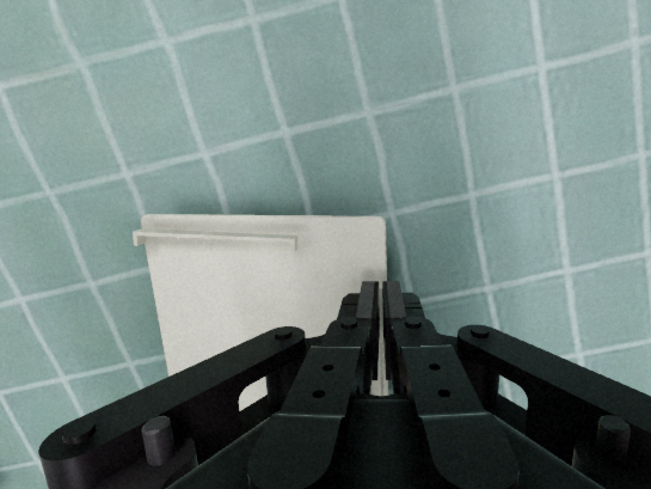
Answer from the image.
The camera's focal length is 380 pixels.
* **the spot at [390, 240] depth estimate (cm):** 18.6
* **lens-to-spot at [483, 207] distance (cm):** 17.4
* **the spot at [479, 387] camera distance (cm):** 9.9
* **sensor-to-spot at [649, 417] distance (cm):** 6.6
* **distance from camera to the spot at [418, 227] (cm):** 18.2
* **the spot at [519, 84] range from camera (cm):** 15.8
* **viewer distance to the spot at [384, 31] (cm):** 16.2
